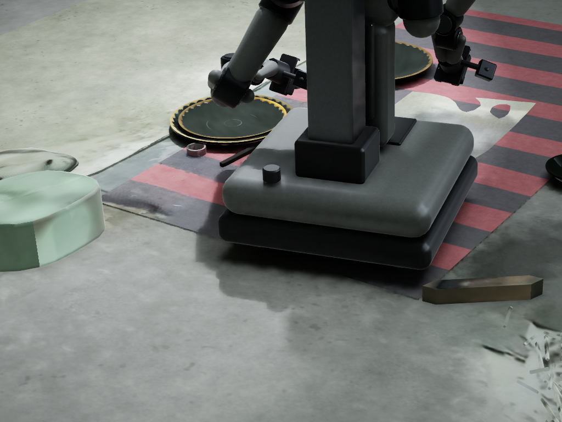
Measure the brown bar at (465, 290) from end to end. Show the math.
Real size ≈ 25.4 cm
Endpoints: (422, 293), (542, 286)
Apparent size = √((542 − 422)² + (293 − 286)²) = 120 px
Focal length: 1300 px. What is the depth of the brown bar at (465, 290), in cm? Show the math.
Distance = focal length × real size / apparent size = 1300 × 25.4 / 120 = 275.2 cm
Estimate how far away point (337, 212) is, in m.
2.770
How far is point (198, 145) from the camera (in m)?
3.468
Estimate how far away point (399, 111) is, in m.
3.646
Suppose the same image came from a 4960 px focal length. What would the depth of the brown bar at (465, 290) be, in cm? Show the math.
Distance = focal length × real size / apparent size = 4960 × 25.4 / 120 = 1049.9 cm
